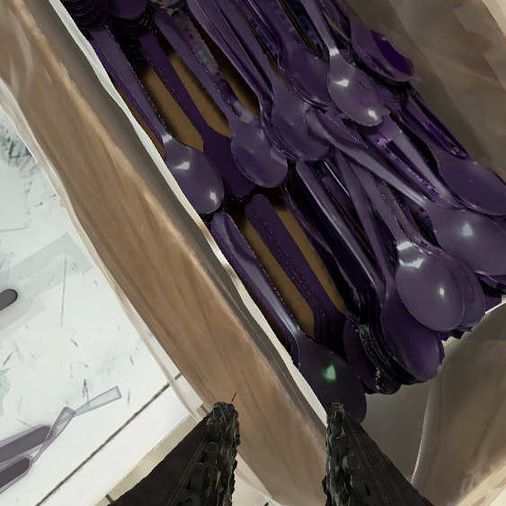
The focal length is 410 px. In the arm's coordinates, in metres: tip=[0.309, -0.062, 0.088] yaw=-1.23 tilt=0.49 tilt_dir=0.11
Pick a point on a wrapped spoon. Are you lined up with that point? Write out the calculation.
Wrapped spoon: at (22, 276)
Spot straight below the gripper: (259, 367)
Error right in the picture ≈ -0.172 m
Error up in the picture ≈ 0.041 m
Picture right, in the arm's axes = (cos(yaw), sin(yaw)) = (cos(-1.23), sin(-1.23)) = (0.334, -0.942)
Picture up, in the arm's axes = (-sin(yaw), cos(yaw)) = (0.942, 0.334)
Move = error right · picture right + error up · picture up = -0.172 · (0.334, -0.942) + 0.041 · (0.942, 0.334) = (-0.019, 0.176) m
Target = tip + move = (0.309, -0.062) + (-0.019, 0.176) = (0.290, 0.114) m
Distance to move = √((-0.019)² + 0.176²) = 0.177 m
Lined up (within 0.02 m)? 0.177 ≥ 0.02, so no
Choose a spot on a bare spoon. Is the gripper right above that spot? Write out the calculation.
Bare spoon: at (490, 255)
Spot straight below the gripper: (259, 367)
Error right in the picture ≈ 0.136 m
Error up in the picture ≈ 0.060 m
Picture right, in the arm's axes = (cos(yaw), sin(yaw)) = (cos(-1.23), sin(-1.23)) = (0.334, -0.942)
Picture up, in the arm's axes = (-sin(yaw), cos(yaw)) = (0.942, 0.334)
Move = error right · picture right + error up · picture up = 0.136 · (0.334, -0.942) + 0.060 · (0.942, 0.334) = (0.102, -0.108) m
Target = tip + move = (0.309, -0.062) + (0.102, -0.108) = (0.411, -0.170) m
Distance to move = √(0.102² + (-0.108)²) = 0.149 m
Lined up (within 0.02 m)? 0.149 ≥ 0.02, so no
